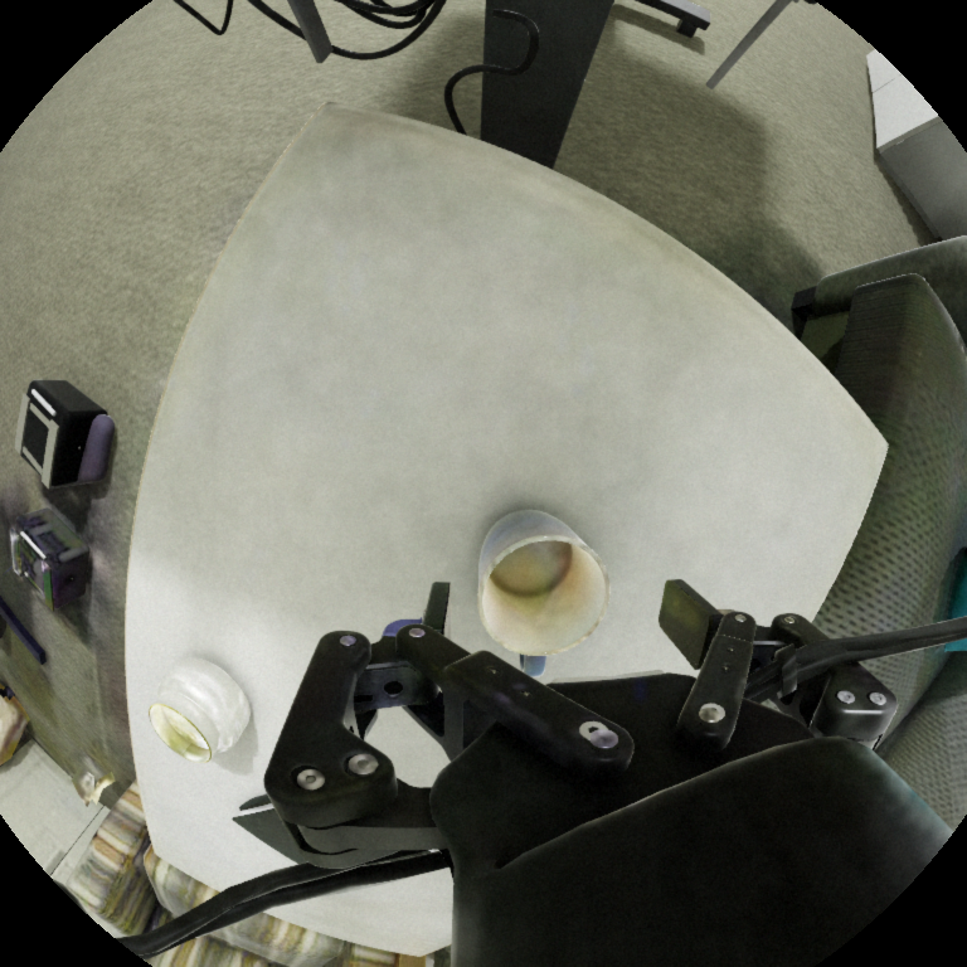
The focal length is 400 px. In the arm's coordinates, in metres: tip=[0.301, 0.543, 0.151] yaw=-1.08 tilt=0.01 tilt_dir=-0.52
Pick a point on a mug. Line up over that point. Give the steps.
Mug: pixel (519, 573)
Where the gripper would land: (532, 541)
Gap right in the picture ≈ -0.007 m
Gap up in the picture ≈ -0.021 m
Picture right, in the arm's axes = (cos(yaw), sin(yaw)) = (cos(-1.08), sin(-1.08)) = (0.471, -0.882)
Picture up, in the arm's axes = (-sin(yaw), cos(yaw)) = (0.882, 0.471)
Move = gap right × picture right + gap up × picture up = -0.007 × (0.471, -0.882) + (-0.021) × (0.882, 0.471) = (-0.022, -0.004) m
Target = tip + move = (0.301, 0.543) + (-0.022, -0.004) = (0.279, 0.539) m
Length of the move = √((-0.022)² + (-0.004)²) = 0.022 m
Already lined up (within 0.02 m)? 0.022 ≥ 0.02, so no
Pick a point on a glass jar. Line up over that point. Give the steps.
Glass jar: pixel (185, 722)
Where the gripper would land: (532, 541)
Gap right in the picture ≈ -0.257 m
Gap up in the picture ≈ -0.155 m
Picture right, in the arm's axes = (cos(yaw), sin(yaw)) = (cos(-1.08), sin(-1.08)) = (0.471, -0.882)
Picture up, in the arm's axes = (-sin(yaw), cos(yaw)) = (0.882, 0.471)
Move = gap right × picture right + gap up × picture up = -0.257 × (0.471, -0.882) + (-0.155) × (0.882, 0.471) = (-0.258, 0.154) m
Target = tip + move = (0.301, 0.543) + (-0.258, 0.154) = (0.043, 0.697) m
Length of the move = √((-0.258)² + 0.154²) = 0.300 m
Already lined up (within 0.02 m)? 0.300 ≥ 0.02, so no
